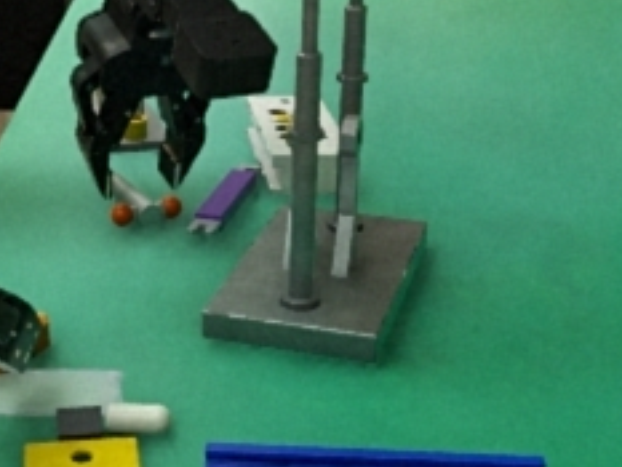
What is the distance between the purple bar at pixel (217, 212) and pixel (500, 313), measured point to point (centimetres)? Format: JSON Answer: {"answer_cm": 21.2}
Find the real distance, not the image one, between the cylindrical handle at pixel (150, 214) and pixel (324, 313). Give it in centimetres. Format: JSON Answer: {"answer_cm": 20.2}
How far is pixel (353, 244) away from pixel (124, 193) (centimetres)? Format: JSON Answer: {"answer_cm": 20.2}
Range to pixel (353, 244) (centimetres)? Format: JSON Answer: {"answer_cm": 78.8}
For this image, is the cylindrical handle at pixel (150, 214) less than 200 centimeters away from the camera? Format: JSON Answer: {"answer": true}
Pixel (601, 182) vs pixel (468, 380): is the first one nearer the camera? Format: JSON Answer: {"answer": false}
